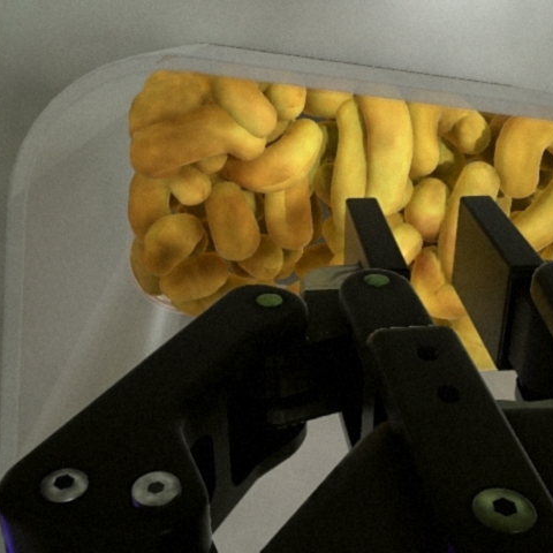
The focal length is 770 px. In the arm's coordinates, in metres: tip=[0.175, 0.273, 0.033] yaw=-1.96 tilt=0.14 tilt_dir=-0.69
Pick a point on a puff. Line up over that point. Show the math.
Puff: at (166, 242)
Going straight down, the gripper lands at: (369, 181)
Error right in the picture ≈ -0.060 m
Error up in the picture ≈ -0.016 m
Picture right, in the arm's axes = (cos(yaw), sin(yaw)) = (cos(-1.96), sin(-1.96)) = (-0.379, -0.925)
Picture up, in the arm's axes = (-sin(yaw), cos(yaw)) = (0.925, -0.379)
Move = error right × picture right + error up × picture up = -0.060 × (-0.379, -0.925) + (-0.016) × (0.925, -0.379) = (0.008, 0.062) m
New position = tip + move = (0.175, 0.273) + (0.008, 0.062) = (0.183, 0.335) m
Length of the move = √(0.008² + 0.062²) = 0.063 m
Lined up to begin with (within 0.02 m)? 0.063 ≥ 0.02, so no
